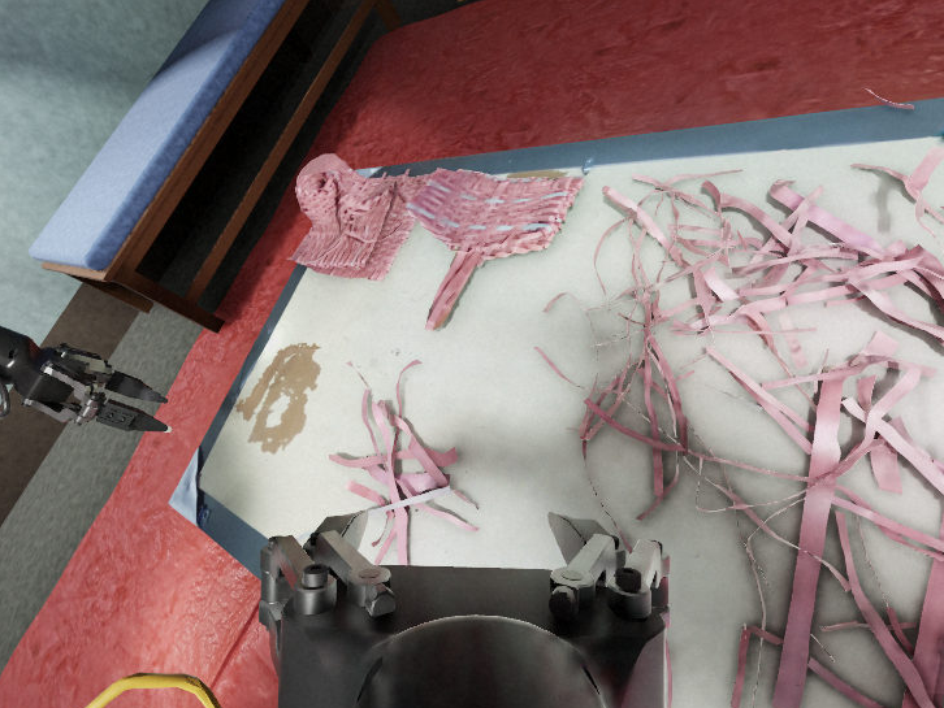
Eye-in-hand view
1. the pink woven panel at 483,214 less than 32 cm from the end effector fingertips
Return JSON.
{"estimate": false}
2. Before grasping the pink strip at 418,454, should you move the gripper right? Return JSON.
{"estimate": false}
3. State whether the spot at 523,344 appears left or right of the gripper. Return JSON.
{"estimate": "right"}
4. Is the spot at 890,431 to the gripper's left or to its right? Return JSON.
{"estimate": "right"}
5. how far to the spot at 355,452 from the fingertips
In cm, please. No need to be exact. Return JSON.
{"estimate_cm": 30}
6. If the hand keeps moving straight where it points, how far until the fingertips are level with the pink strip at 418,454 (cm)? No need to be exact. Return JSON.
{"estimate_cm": 22}
